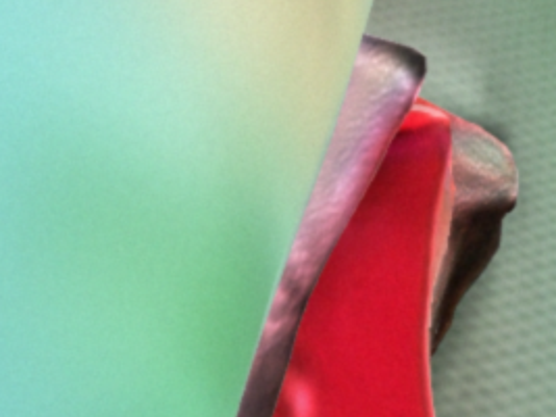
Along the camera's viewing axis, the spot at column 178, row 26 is 60 millimetres out.
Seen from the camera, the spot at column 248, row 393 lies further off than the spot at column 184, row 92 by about 97 millimetres.
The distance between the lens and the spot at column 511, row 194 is 275 millimetres.
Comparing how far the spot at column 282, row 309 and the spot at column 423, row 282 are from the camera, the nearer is the spot at column 282, row 309.
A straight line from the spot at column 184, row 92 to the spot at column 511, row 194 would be 238 millimetres long.
